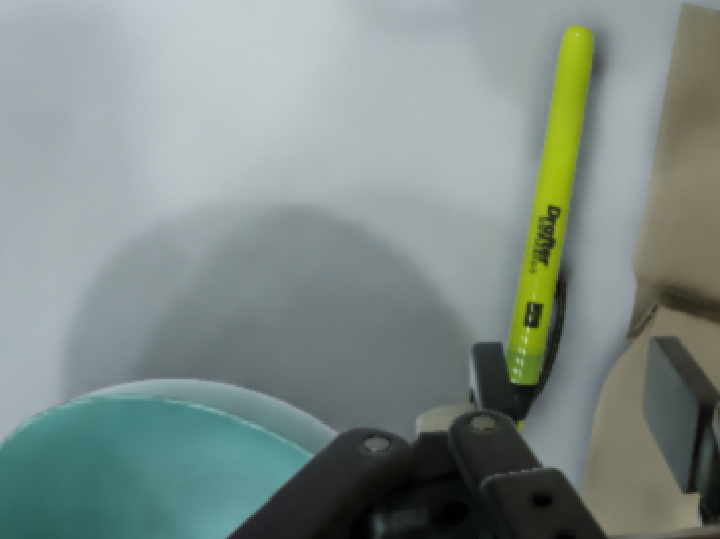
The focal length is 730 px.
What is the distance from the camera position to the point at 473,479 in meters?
0.106

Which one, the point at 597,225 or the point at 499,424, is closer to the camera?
the point at 499,424

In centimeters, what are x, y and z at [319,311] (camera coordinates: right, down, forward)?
(-1.5, 1.5, 25.9)

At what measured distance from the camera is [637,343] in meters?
0.231

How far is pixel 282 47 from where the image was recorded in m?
0.249

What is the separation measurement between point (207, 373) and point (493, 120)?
5.50 inches

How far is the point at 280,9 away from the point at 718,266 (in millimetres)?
179

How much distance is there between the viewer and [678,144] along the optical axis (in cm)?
22.9

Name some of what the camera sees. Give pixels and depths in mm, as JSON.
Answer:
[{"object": "yellow green pencil", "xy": [548, 250], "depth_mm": 232}]

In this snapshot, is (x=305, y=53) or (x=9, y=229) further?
(x=9, y=229)

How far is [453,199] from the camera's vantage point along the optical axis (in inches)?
9.72

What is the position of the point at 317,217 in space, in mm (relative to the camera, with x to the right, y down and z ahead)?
(-15, -18, 255)

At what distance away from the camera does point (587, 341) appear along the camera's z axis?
24.6 cm

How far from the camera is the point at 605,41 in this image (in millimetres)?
232

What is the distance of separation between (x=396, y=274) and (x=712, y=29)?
14.2 cm

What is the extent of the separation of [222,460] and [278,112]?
131 millimetres

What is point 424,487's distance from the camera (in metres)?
0.115
